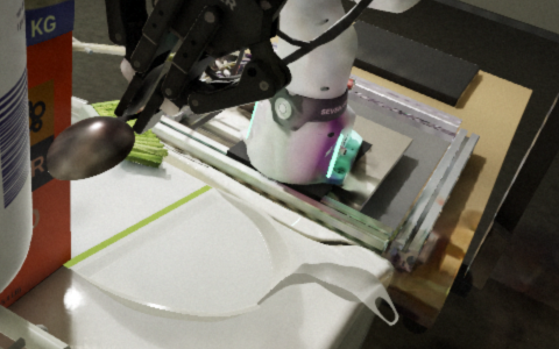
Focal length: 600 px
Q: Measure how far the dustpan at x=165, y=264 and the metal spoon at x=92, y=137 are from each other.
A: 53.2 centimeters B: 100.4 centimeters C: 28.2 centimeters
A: C
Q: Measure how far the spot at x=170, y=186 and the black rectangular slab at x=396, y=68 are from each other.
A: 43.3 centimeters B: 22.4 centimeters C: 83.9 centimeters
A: C
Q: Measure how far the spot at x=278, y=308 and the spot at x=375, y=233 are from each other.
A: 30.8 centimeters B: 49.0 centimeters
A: A
